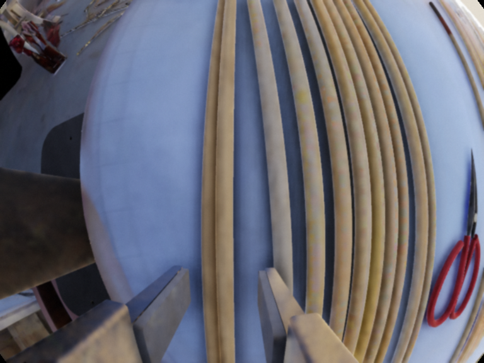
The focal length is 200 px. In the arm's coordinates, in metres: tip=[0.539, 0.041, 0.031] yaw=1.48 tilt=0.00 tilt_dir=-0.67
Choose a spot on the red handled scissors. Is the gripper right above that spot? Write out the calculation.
Red handled scissors: pixel (431, 312)
Going straight down, the gripper lands at: (224, 283)
Error right in the image ~ 0.157 m
Error up in the image ~ -0.055 m
Image right, in the arm's axes = (cos(yaw), sin(yaw)) = (cos(1.48), sin(1.48)) = (0.091, 0.996)
Image up, in the arm's axes = (-sin(yaw), cos(yaw)) = (-0.996, 0.091)
Move = error right * image right + error up * image up = 0.157 * (0.091, 0.996) + (-0.055) * (-0.996, 0.091) = (0.069, 0.151) m
Target = tip + move = (0.539, 0.041) + (0.069, 0.151) = (0.608, 0.192) m
Distance to move = sqrt(0.069**2 + 0.151**2) = 0.166 m
Lined up (within 0.02 m)? 0.166 >= 0.02, so no
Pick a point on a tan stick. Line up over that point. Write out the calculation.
Tan stick: pixel (409, 315)
Going straight down, the gripper lands at: (224, 283)
Error right in the image ~ 0.128 m
Error up in the image ~ -0.047 m
Image right, in the arm's axes = (cos(yaw), sin(yaw)) = (cos(1.48), sin(1.48)) = (0.091, 0.996)
Image up, in the arm's axes = (-sin(yaw), cos(yaw)) = (-0.996, 0.091)
Move = error right * image right + error up * image up = 0.128 * (0.091, 0.996) + (-0.047) * (-0.996, 0.091) = (0.058, 0.123) m
Target = tip + move = (0.539, 0.041) + (0.058, 0.123) = (0.597, 0.164) m
Distance to move = sqrt(0.058**2 + 0.123**2) = 0.136 m
Lined up to begin with (within 0.02 m)? 0.136 >= 0.02, so no
